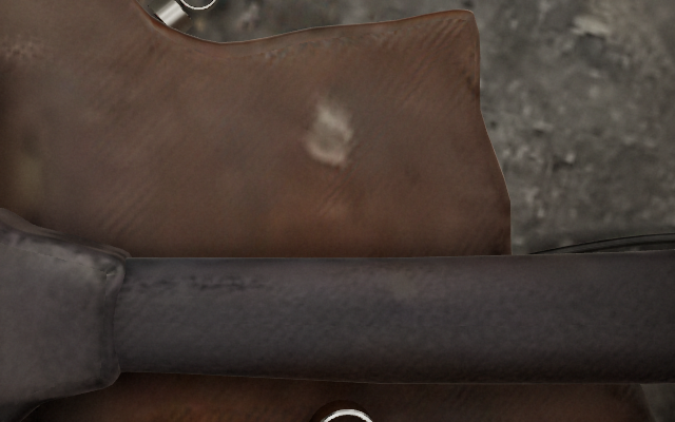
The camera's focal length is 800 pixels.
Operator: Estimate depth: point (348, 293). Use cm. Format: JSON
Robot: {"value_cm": 17.6}
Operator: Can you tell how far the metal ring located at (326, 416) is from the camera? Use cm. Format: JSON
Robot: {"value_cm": 18.9}
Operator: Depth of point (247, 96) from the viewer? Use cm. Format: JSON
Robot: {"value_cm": 19.1}
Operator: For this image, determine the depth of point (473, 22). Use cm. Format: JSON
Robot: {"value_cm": 20.9}
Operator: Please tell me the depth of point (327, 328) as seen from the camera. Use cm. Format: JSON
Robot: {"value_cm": 17.5}
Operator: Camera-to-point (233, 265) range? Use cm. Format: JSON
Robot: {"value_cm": 17.6}
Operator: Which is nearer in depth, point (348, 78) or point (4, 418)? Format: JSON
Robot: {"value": "point (4, 418)"}
